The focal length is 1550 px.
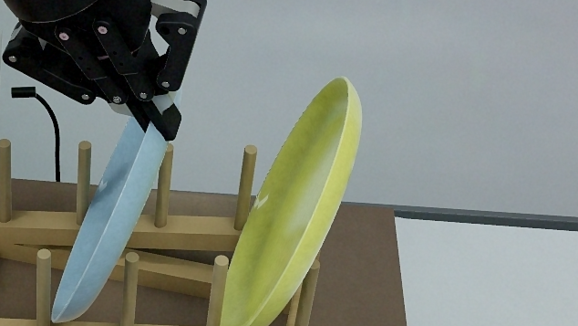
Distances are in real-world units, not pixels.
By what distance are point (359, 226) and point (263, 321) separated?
0.28 m

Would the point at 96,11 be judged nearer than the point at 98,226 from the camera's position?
Yes

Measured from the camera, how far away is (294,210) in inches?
40.38

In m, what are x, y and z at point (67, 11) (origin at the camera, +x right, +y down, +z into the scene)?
(-0.119, -0.081, 0.841)

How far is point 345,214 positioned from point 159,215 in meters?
0.18

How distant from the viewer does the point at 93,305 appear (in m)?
1.12

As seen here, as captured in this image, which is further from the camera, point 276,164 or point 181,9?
point 276,164

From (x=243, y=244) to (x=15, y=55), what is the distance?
24.4cm

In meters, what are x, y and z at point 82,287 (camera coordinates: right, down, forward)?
(-0.125, 0.075, 0.943)

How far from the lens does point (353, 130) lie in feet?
3.07

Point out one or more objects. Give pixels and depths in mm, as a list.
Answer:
- yellow plate (325, 155): 1013 mm
- light blue plate (129, 193): 925 mm

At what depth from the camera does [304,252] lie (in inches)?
35.88

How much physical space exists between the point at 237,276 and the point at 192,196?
158 millimetres

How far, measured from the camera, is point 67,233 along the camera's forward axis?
1111 mm

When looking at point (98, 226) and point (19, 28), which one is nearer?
point (19, 28)

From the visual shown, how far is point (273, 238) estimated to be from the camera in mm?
1048

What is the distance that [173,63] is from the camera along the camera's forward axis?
0.89 meters

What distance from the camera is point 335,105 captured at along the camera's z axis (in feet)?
3.39
